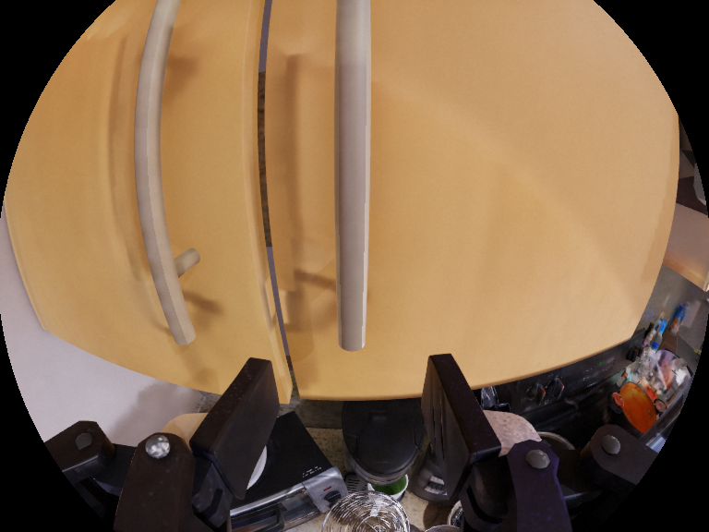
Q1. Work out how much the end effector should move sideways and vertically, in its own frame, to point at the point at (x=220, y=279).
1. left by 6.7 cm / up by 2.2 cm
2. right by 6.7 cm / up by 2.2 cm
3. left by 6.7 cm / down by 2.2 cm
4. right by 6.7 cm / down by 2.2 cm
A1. 1

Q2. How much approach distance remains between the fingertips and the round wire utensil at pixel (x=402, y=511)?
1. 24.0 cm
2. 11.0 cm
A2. 2

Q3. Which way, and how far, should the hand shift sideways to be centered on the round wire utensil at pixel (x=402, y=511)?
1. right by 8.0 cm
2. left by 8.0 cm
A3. 1

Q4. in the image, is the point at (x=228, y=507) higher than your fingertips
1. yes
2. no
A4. 2

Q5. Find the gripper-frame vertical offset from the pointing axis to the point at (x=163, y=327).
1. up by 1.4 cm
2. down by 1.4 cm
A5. 2

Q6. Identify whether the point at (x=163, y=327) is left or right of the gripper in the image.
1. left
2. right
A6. 1

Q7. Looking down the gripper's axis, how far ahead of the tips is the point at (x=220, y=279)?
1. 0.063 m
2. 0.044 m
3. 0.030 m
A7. 2

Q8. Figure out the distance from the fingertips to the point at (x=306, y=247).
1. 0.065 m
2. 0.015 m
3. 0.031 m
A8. 1

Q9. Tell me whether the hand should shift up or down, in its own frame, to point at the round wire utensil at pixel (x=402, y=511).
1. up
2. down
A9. 2

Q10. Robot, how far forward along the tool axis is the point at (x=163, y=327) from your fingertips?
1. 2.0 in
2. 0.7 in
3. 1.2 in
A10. 1

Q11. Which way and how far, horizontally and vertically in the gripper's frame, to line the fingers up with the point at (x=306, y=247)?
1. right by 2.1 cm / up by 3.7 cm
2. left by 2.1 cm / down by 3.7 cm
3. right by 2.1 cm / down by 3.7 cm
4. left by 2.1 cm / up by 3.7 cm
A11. 4

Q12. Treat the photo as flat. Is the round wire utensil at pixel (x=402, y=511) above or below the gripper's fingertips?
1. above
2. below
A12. 2

